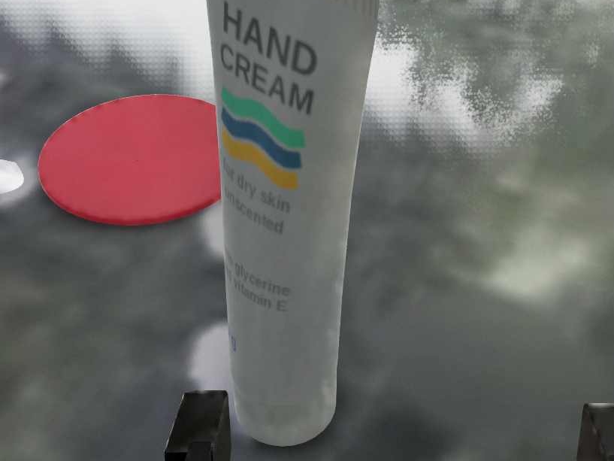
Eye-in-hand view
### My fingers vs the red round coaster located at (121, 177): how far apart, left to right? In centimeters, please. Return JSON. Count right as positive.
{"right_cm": -11.0}

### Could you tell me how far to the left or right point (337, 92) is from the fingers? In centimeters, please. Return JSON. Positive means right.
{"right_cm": -1.4}

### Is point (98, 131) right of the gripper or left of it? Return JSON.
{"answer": "left"}

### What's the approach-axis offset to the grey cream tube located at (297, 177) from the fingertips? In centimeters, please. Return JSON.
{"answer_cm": 4.8}

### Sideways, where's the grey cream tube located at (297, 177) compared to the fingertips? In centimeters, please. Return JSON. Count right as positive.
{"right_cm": -2.4}

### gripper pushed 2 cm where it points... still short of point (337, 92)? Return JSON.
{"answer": true}

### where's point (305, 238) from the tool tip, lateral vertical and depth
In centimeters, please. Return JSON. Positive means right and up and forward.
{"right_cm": -2.3, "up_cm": 1.6, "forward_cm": 5.1}

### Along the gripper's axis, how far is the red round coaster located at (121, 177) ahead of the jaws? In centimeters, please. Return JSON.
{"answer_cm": 19.6}

